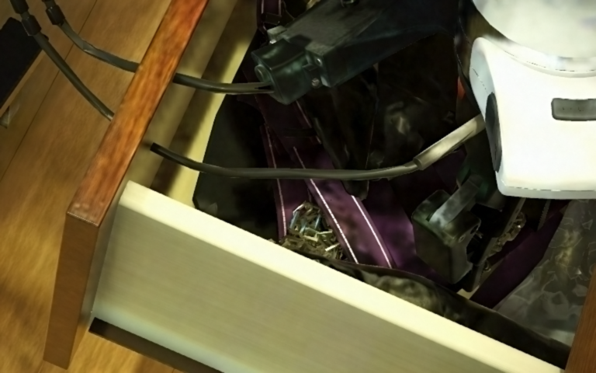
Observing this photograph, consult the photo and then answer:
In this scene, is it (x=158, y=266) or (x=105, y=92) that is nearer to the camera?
(x=158, y=266)

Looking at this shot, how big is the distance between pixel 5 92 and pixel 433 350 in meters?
0.993

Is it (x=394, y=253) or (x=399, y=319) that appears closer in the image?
(x=399, y=319)

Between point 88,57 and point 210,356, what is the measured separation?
1.012 metres

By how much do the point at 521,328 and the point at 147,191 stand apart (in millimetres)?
244

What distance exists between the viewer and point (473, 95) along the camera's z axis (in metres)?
0.628

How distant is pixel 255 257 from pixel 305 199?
0.176 m

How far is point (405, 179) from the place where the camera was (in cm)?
84.6

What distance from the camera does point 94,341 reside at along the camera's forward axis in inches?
61.76

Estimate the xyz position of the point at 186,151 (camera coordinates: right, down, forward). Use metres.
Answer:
(-0.067, -0.021, 0.825)

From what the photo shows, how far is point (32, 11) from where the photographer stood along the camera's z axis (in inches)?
67.69

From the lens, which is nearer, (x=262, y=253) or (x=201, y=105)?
(x=262, y=253)

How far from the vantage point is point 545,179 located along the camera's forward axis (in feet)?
1.886

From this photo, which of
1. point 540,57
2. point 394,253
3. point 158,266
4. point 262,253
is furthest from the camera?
point 394,253

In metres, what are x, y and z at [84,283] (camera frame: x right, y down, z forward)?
(-0.102, 0.046, 0.656)

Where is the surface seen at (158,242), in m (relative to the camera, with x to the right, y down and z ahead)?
(-0.065, 0.026, 0.644)

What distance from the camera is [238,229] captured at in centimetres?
62.7

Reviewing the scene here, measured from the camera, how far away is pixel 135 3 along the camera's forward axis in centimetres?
175.6

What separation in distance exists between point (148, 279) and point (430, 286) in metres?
0.152

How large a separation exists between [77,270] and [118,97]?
3.510 feet

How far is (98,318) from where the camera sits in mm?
767

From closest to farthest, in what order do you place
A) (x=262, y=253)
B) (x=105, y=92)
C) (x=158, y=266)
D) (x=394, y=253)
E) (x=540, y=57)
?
1. (x=540, y=57)
2. (x=262, y=253)
3. (x=158, y=266)
4. (x=394, y=253)
5. (x=105, y=92)

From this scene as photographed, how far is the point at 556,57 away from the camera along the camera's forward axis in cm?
57.9
